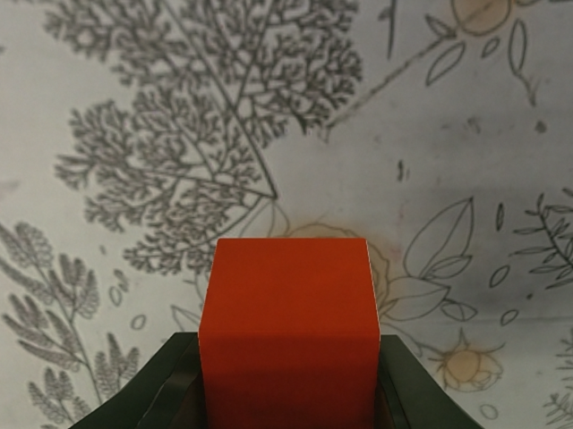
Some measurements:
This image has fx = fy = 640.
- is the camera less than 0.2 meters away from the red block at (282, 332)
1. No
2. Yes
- 2
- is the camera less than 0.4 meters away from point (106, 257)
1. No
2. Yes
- 2
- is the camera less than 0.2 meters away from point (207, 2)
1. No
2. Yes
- 2
